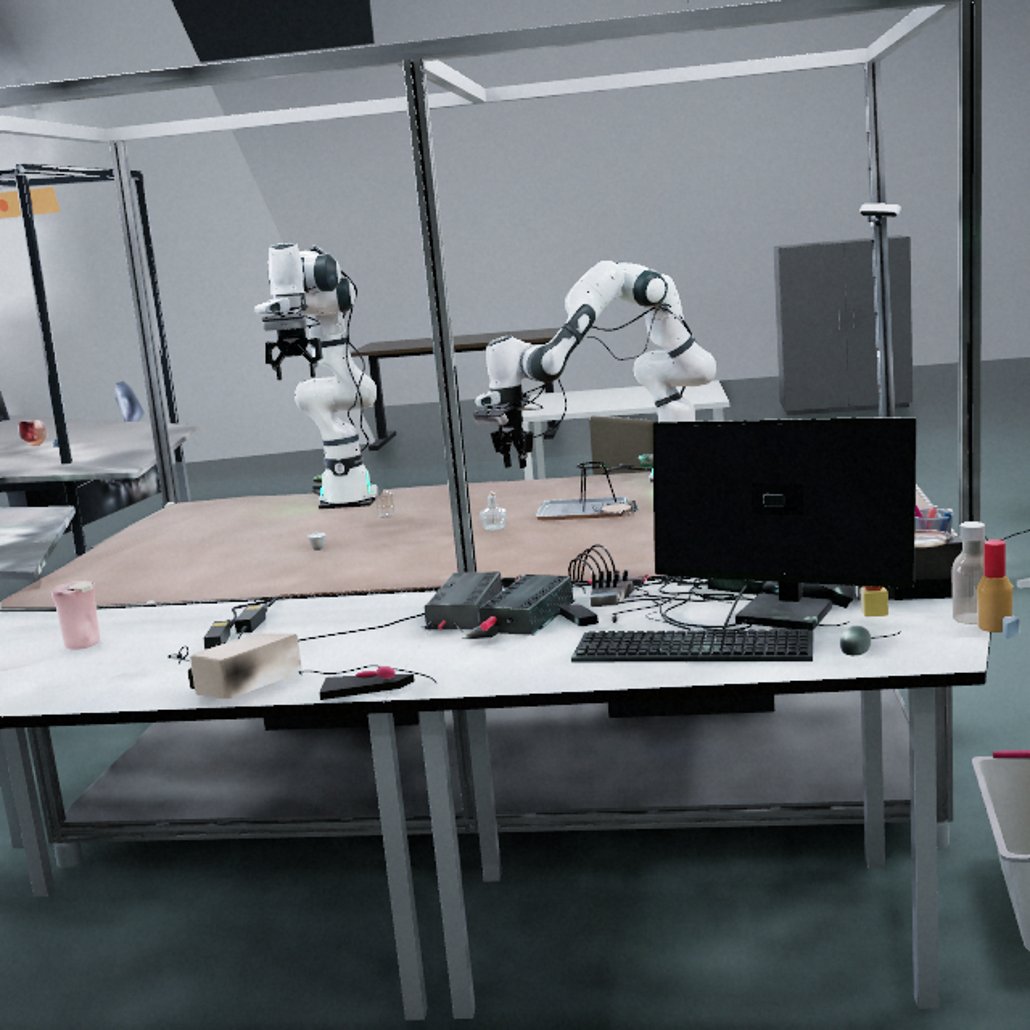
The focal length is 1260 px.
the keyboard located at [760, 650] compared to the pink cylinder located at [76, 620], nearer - the keyboard
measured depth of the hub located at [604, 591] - 2.8m
